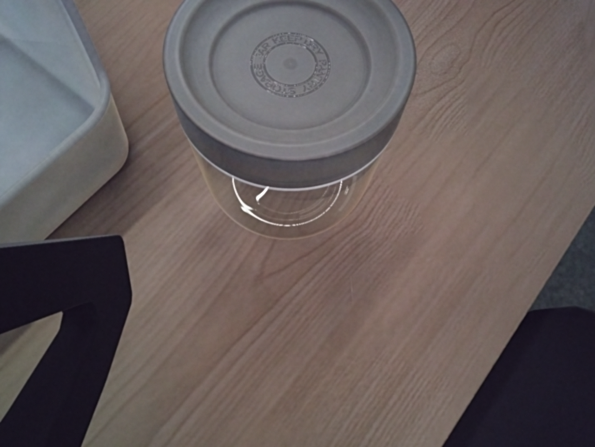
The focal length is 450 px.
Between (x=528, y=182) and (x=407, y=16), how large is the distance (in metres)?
0.117

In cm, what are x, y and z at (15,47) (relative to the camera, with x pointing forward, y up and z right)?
(23.2, 9.2, -14.7)

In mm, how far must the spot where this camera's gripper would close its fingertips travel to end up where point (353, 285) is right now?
117

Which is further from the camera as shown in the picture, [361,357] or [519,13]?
[519,13]

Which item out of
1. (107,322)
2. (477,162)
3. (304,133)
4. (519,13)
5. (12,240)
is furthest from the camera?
(519,13)

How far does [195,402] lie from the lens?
18.1 cm

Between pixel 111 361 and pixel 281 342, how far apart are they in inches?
4.66

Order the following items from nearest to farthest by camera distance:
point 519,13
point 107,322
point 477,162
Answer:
point 107,322, point 477,162, point 519,13

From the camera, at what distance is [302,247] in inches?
8.11

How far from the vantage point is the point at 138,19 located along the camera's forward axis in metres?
0.250

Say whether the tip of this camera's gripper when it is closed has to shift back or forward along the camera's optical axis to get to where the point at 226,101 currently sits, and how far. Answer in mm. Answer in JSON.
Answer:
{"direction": "forward", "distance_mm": 53}

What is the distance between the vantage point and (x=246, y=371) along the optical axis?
186mm

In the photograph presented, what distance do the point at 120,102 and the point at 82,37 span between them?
0.226 ft

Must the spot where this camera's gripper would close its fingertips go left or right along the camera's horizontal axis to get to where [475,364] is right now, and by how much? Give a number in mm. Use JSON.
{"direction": "right", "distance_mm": 59}

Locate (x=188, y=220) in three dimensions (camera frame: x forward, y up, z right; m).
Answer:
(0.209, 0.001, -0.051)

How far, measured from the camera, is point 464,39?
0.253 meters

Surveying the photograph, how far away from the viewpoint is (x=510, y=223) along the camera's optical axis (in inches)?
8.42

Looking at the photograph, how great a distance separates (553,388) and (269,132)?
0.329 m

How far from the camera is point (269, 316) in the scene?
194mm

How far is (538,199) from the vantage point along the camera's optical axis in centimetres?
21.9

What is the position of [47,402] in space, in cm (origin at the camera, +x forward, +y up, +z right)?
(6.3, -2.5, -3.6)

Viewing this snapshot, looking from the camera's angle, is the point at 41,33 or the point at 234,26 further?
the point at 41,33

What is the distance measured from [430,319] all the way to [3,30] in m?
0.251

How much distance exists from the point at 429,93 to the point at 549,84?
0.067m

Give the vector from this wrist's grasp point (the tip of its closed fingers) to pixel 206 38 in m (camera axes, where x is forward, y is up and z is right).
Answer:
(0.059, 0.068, -0.046)

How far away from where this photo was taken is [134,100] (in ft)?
0.758
